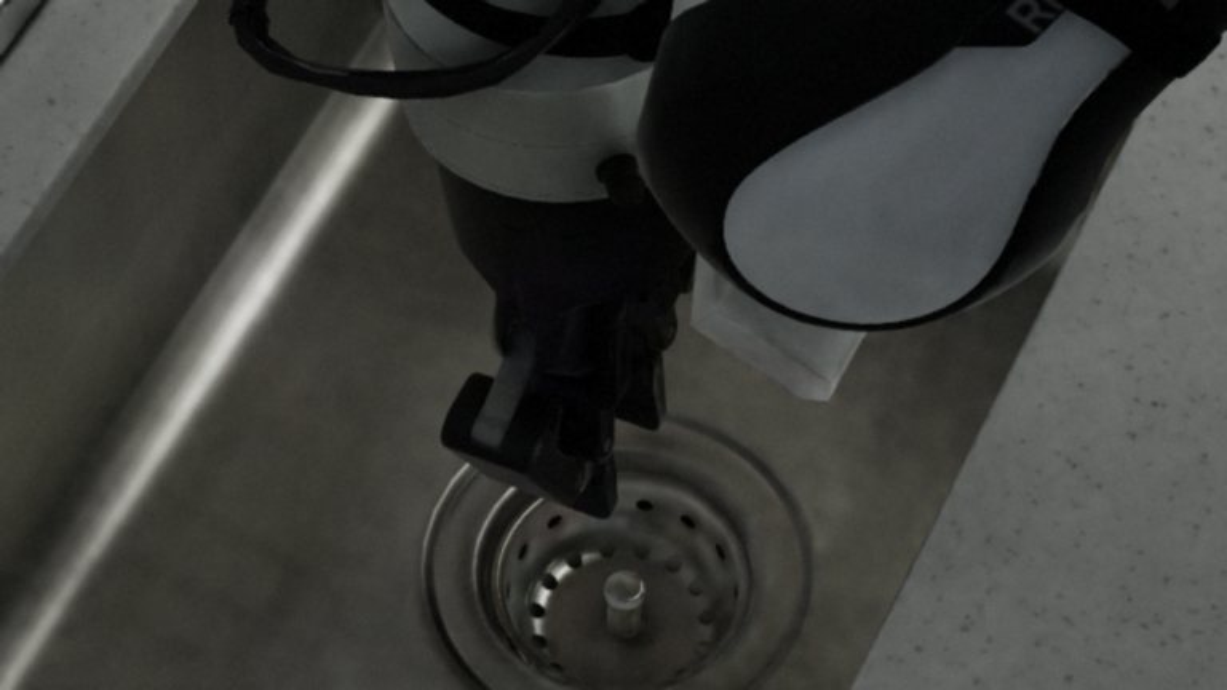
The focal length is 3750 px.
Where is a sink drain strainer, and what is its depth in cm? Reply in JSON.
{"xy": [596, 606], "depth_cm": 119.0}
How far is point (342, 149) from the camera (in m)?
1.24
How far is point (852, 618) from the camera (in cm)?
114.9
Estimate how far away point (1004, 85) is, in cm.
79.0
